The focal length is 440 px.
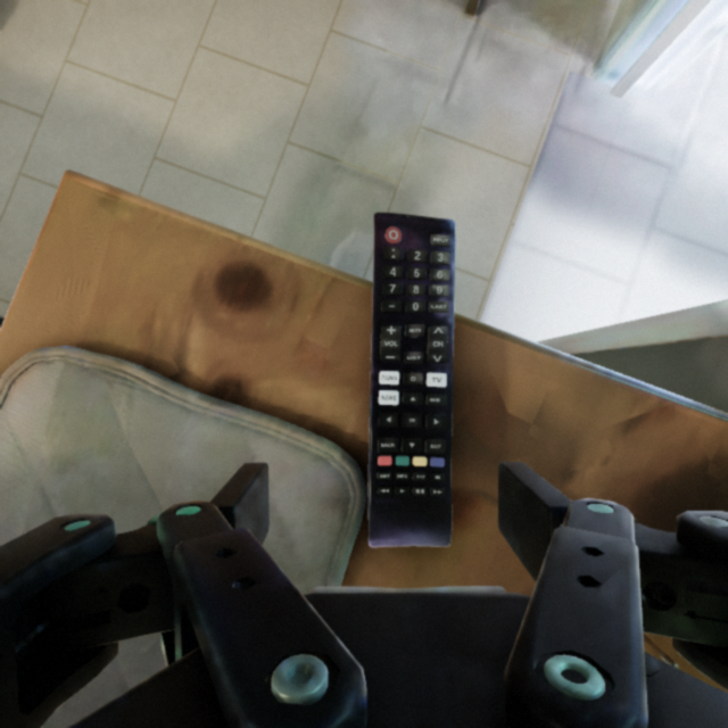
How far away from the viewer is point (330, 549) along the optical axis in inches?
9.43

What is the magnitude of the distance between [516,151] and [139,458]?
1221mm

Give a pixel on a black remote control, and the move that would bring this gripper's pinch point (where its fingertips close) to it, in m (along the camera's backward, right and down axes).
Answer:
[395, 413], offset (-0.083, 0.010, -0.014)

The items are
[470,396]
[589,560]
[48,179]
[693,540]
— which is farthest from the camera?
[48,179]

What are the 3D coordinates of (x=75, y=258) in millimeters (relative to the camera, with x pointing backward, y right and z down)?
(-253, -164, -60)

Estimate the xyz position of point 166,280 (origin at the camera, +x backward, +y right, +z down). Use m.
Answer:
(-0.254, -0.112, -0.048)

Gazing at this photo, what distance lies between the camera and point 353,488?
9.49 inches

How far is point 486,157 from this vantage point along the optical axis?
1161 mm

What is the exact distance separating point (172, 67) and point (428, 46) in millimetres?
672

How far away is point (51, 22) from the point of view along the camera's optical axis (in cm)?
116.2

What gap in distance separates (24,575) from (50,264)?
0.241 metres

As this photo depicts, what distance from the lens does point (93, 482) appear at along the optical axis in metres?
0.236

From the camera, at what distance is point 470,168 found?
115.9cm

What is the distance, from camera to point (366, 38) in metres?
1.169

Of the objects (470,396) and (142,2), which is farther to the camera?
(142,2)

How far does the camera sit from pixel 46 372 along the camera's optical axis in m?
0.238

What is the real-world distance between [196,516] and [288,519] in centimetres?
16.1

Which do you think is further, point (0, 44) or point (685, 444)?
point (0, 44)
